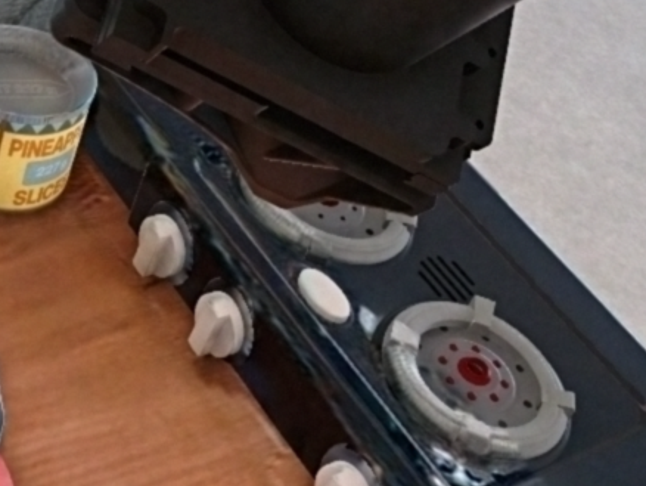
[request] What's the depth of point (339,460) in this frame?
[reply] 20.2 inches
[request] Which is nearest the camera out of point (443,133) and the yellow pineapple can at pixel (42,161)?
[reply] point (443,133)
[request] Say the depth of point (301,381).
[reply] 20.7 inches
